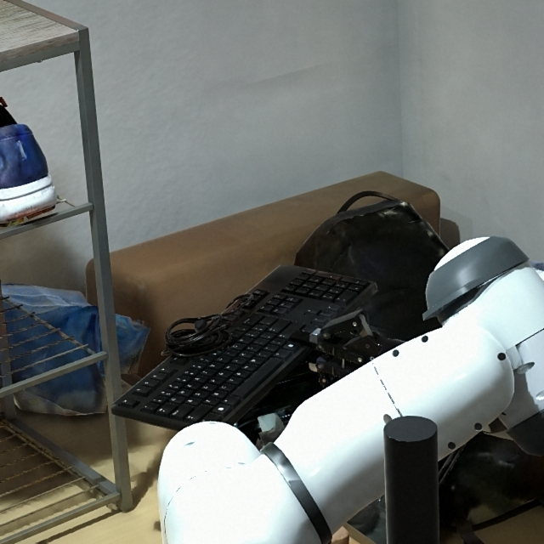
In this photo, of the spot at pixel [93, 65] and the metal shoe rack at pixel [33, 31], the one closer to the camera is the metal shoe rack at pixel [33, 31].
Depth comparison of the spot at pixel [340, 237] and the black keyboard at pixel [231, 371]: the farther is the spot at pixel [340, 237].
Compared with the spot at pixel [247, 405], the spot at pixel [361, 96] is farther from the lens by 1.01 metres.
The scene depth at the spot at pixel [189, 9] is 3.15 metres.
The spot at pixel [165, 280] is at a depth of 3.05 metres.
The spot at pixel [49, 517] appears at a camera distance of 2.58 metres.
